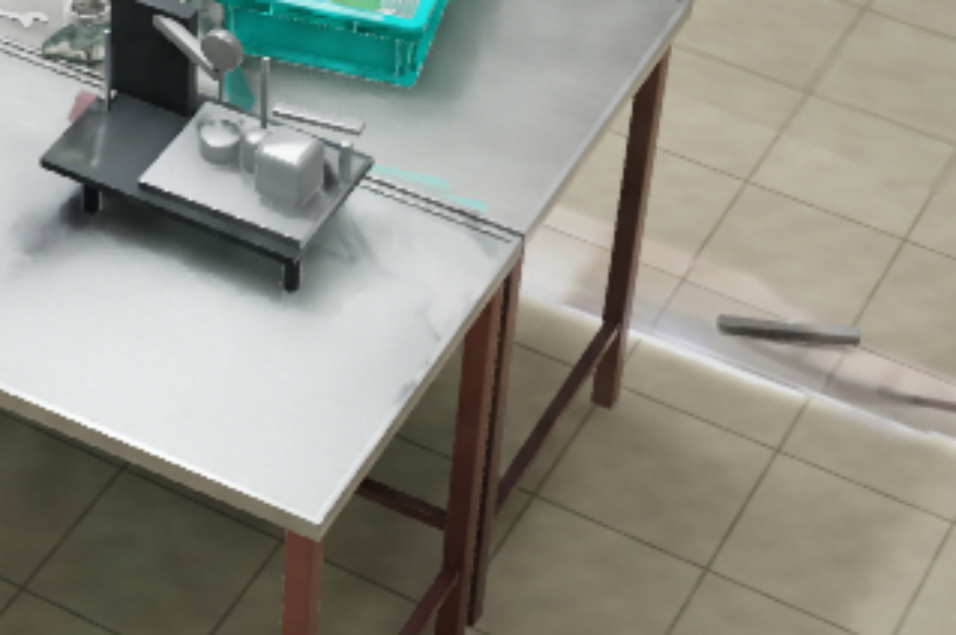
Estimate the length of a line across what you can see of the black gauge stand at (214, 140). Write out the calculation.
Real span ≈ 38.2 cm
Edge pixels: (99, 91), (347, 198)
Apparent span = sqrt((347 - 99)^2 + (198 - 91)^2) = 270 px
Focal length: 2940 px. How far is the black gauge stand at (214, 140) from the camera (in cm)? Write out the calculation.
Distance = focal length * real span / apparent span = 2940 * 38.2 / 270 = 416.0 cm
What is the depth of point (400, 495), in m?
4.472
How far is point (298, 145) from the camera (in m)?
3.858
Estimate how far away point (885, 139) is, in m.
5.434
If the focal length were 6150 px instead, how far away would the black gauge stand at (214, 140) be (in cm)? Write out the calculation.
Distance = focal length * real span / apparent span = 6150 * 38.2 / 270 = 870.1 cm
